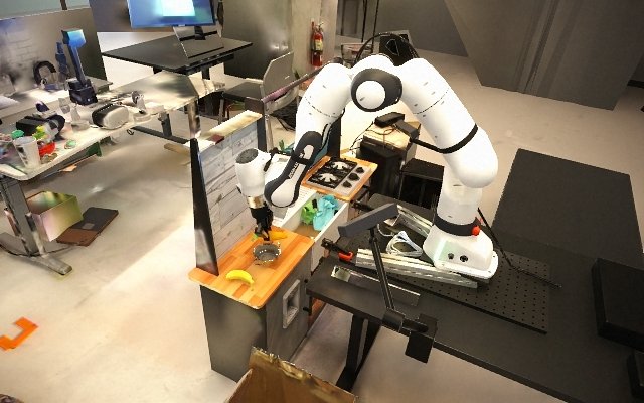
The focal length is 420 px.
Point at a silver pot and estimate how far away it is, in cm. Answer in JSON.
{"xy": [261, 256], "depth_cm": 152.4}
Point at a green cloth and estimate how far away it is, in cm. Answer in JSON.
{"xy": [310, 207], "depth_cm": 184.4}
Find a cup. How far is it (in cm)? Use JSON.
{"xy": [29, 154], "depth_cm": 186.5}
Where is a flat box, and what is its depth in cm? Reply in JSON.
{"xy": [81, 231], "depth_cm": 245.0}
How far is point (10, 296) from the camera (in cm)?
204.5
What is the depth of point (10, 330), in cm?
188.1
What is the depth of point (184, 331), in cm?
192.6
